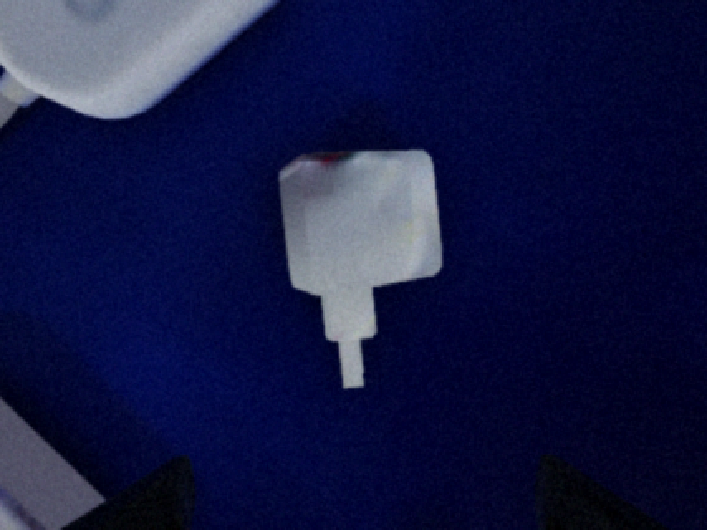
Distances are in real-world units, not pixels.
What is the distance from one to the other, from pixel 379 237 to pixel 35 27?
123 mm

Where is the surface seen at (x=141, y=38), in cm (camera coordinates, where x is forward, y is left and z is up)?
(12.4, 6.5, 6.9)

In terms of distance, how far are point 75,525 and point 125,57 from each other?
124mm

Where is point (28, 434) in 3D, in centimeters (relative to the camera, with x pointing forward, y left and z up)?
(15.0, 11.9, -6.2)

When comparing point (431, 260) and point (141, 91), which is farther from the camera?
point (141, 91)

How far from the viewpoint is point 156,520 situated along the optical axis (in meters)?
0.077

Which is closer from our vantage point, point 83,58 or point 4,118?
point 83,58

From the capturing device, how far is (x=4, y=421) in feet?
0.484

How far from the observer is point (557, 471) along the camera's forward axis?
8.2cm

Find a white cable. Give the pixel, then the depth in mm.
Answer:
(0,111), 144 mm

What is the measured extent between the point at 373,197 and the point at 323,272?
0.026m

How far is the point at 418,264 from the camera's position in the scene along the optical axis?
11.8 cm

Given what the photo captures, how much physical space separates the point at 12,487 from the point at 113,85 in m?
0.133

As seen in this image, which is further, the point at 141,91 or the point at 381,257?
the point at 141,91

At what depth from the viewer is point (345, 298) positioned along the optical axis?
122 millimetres

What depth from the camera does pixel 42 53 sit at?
0.409 ft

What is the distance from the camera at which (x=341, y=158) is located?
0.118m

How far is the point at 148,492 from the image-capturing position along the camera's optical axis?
0.248ft
